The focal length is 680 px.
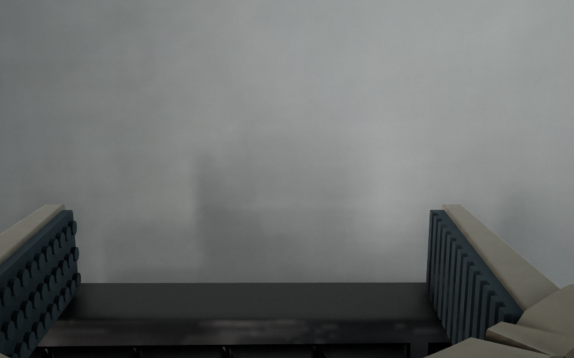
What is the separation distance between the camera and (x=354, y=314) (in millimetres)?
144

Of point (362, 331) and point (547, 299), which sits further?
point (362, 331)

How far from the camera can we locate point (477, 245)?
124 mm

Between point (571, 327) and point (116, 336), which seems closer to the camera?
point (571, 327)

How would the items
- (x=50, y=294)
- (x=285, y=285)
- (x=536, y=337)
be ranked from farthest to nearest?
(x=285, y=285), (x=50, y=294), (x=536, y=337)

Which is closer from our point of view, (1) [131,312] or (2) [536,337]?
(2) [536,337]

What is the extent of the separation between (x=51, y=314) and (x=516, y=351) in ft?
0.30

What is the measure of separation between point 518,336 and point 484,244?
0.05 meters

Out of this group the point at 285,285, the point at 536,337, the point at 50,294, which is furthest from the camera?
the point at 285,285

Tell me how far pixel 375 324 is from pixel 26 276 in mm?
69

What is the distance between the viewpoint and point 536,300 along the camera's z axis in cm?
10.0

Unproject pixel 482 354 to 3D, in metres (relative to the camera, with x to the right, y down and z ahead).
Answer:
(0.021, 0.019, 0.074)

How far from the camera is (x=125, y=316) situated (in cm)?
14.5

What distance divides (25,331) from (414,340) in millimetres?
77

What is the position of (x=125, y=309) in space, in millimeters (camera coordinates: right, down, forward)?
(-35, 28, 147)

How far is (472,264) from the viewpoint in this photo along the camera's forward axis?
4.64 inches

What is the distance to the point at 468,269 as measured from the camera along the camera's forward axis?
0.12 m

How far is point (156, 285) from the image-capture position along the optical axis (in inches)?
6.16

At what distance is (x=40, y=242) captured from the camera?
13.0 centimetres

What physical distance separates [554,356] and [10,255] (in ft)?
0.30

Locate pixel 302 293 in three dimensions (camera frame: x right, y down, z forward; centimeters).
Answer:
(0.3, 2.6, 15.2)

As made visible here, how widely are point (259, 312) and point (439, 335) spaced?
38 millimetres

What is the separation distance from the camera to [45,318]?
130mm
